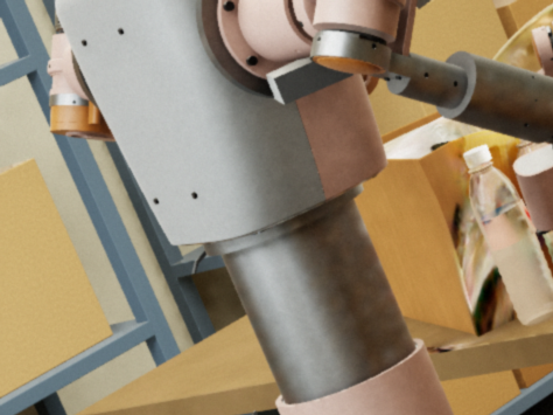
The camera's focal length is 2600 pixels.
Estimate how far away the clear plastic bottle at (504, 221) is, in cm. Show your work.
Actual size ≈ 21.0 cm
Opposite edges: (481, 164), (546, 321)
Size in pixels = √((546 − 481)² + (321 − 164)²) = 170 px
Distance from the camera = focal length × actual size ÷ size in pixels = 2600 × 21.0 ÷ 170 = 321.2 cm
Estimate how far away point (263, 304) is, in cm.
278.1
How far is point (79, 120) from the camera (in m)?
3.075
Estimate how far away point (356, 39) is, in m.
2.390
